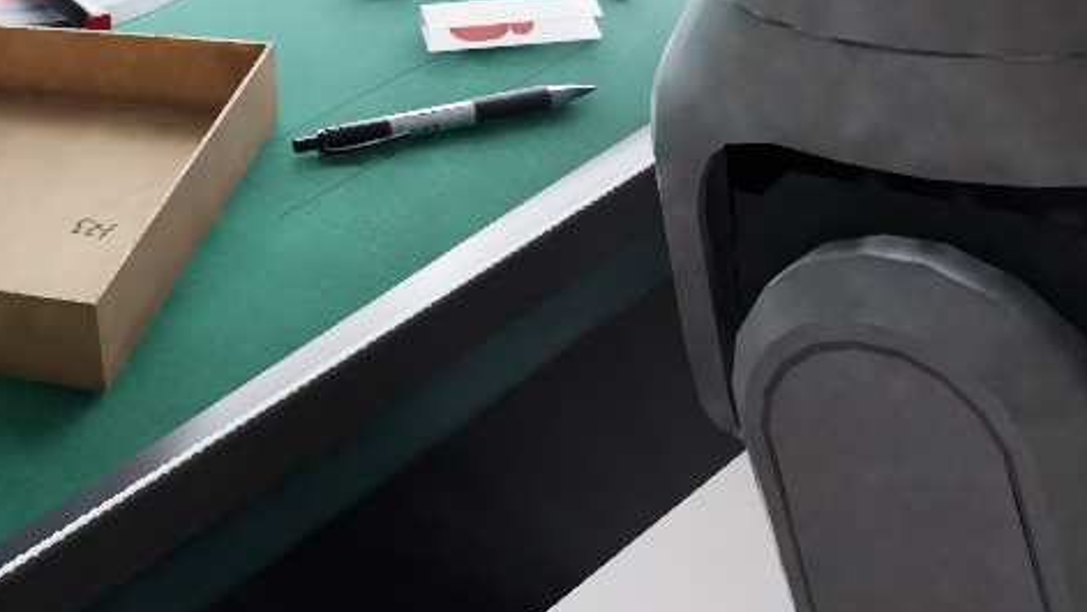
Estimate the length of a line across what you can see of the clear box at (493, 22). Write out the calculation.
True size ≈ 9.1 cm
Edge pixels: (422, 28), (602, 14)
Size in pixels = √((602 − 422)² + (28 − 14)²) = 181 px
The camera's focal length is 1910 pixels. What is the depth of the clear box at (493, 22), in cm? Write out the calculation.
Depth = focal length × true size ÷ size in pixels = 1910 × 9.1 ÷ 181 = 96.0 cm
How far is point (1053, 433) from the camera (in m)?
0.570
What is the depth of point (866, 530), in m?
0.630
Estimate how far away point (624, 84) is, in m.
0.925
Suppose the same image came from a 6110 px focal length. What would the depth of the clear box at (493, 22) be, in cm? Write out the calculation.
Depth = focal length × true size ÷ size in pixels = 6110 × 9.1 ÷ 181 = 307.2 cm
